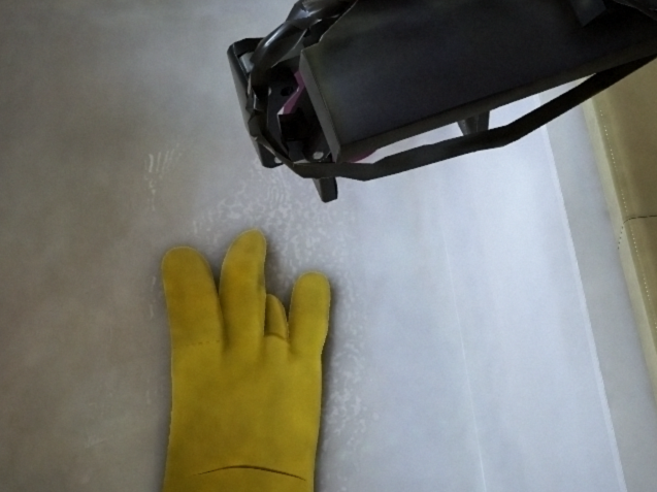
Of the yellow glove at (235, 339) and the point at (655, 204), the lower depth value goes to the point at (655, 204).
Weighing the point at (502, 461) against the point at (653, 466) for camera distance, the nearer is the point at (653, 466).
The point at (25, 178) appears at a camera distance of 34 inches.
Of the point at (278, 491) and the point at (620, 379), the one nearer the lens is the point at (620, 379).
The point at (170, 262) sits 32 inches from the camera.
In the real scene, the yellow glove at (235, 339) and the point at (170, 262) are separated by 3 inches, point to point.
